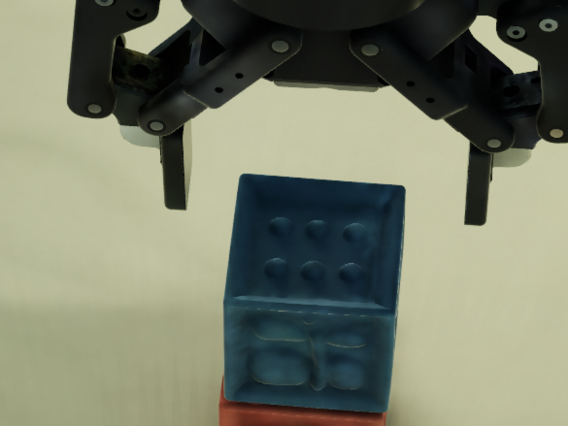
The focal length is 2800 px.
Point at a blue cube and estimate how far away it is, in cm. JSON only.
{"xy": [338, 246], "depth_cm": 90.5}
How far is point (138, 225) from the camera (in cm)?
104.4
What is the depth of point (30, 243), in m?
1.037
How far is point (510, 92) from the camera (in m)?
0.836
